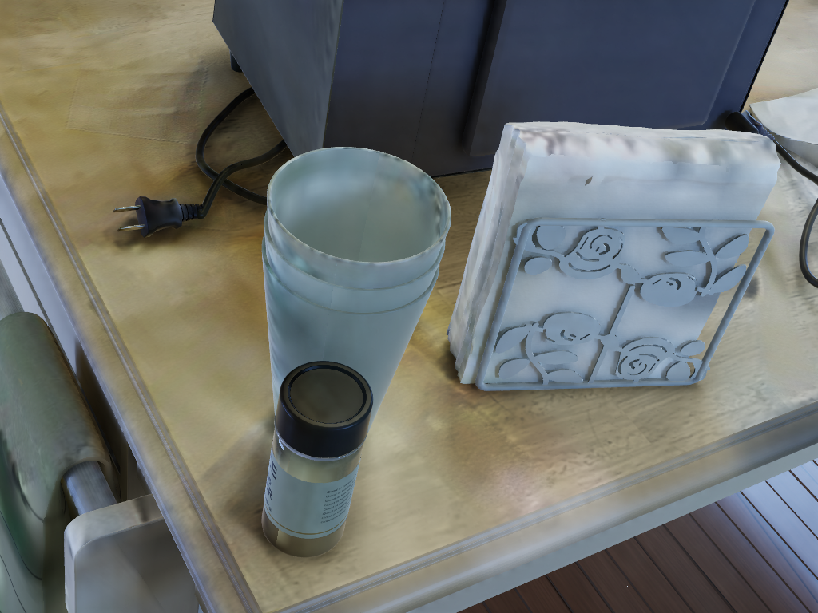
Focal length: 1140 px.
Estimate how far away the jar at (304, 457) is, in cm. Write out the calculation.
True size ≈ 4.3 cm
Edges: (270, 451), (358, 467)
Apparent size = √((358 - 270)² + (467 - 451)²) = 89 px
Distance from the camera = focal length × true size / apparent size = 1140 × 4.3 / 89 = 55.1 cm
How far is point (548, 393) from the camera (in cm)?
70.4
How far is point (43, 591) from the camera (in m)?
0.79
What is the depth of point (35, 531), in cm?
75.1
